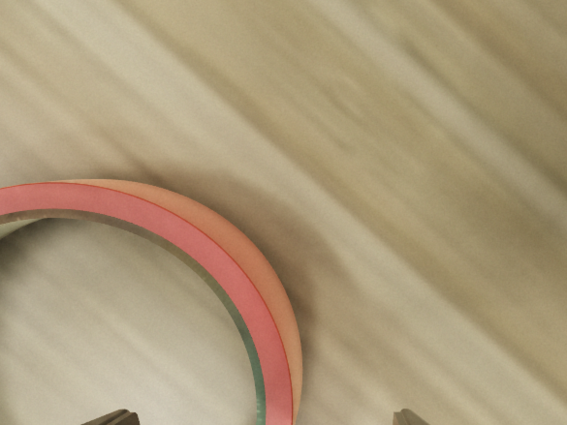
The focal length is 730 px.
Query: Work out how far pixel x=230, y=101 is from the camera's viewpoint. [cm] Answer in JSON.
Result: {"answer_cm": 16}
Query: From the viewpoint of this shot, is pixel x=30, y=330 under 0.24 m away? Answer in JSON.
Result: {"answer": true}
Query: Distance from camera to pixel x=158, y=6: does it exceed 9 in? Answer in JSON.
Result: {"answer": false}
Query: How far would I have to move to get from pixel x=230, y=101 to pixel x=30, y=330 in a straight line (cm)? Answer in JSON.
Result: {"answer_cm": 7}
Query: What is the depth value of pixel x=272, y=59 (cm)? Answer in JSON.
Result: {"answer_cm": 16}
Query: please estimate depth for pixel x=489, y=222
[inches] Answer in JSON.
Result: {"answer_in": 6}
